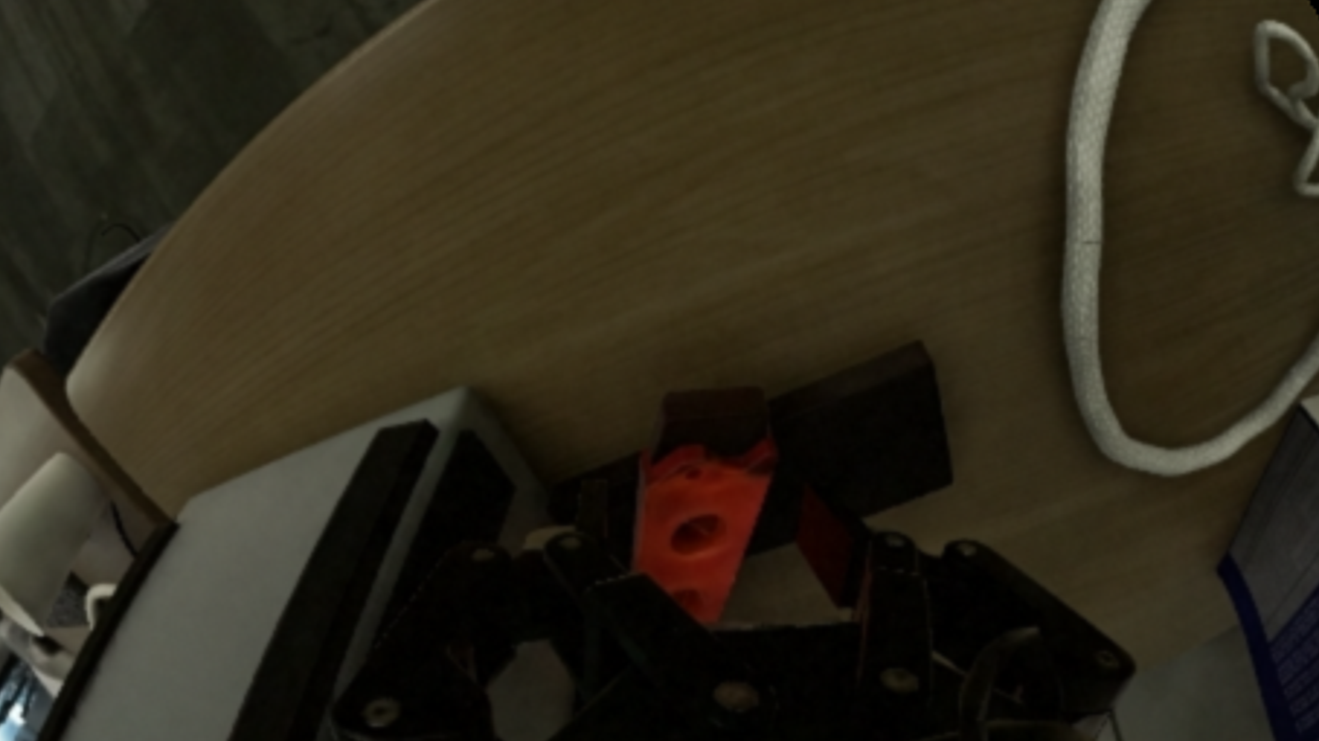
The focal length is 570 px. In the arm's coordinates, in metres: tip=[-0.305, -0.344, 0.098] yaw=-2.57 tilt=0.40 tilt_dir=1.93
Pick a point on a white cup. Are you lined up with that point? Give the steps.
White cup: at (62, 524)
Spot straight below the gripper: (702, 491)
Offset right in the picture ≈ -0.393 m
Offset up in the picture ≈ -0.093 m
Picture right, in the arm's axes = (cos(yaw), sin(yaw)) = (cos(-2.57), sin(-2.57)) = (-0.841, -0.541)
Picture up, in the arm's axes = (-sin(yaw), cos(yaw)) = (0.541, -0.841)
Move = offset right × picture right + offset up × picture up = -0.393 × (-0.841, -0.541) + (-0.093) × (0.541, -0.841) = (0.280, 0.291) m
Goal = tip + move = (-0.305, -0.344) + (0.280, 0.291) = (-0.025, -0.053) m
Length of the move = √(0.280² + 0.291²) = 0.404 m
Lined up (within 0.02 m)? 0.404 ≥ 0.02, so no
